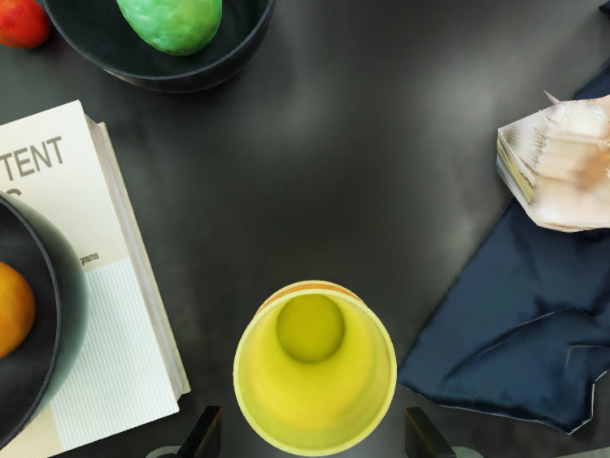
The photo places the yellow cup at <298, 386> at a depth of 8 inches.
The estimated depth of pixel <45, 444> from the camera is 9 inches.
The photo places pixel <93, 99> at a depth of 11 inches.
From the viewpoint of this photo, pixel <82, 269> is 8 inches away.
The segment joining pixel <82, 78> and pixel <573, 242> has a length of 17 inches.
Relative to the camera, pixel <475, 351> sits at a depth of 10 inches.
